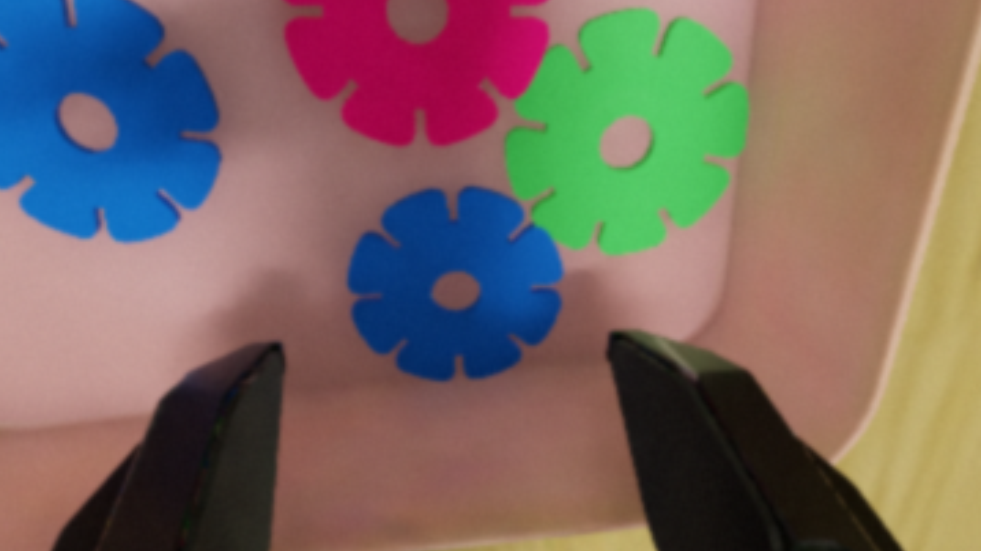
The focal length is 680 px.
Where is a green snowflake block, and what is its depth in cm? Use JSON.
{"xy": [579, 108], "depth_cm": 11.3}
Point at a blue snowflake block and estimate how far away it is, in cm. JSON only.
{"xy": [39, 12], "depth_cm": 10.1}
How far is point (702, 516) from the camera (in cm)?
7.7
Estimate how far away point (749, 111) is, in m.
0.115
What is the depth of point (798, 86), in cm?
10.2
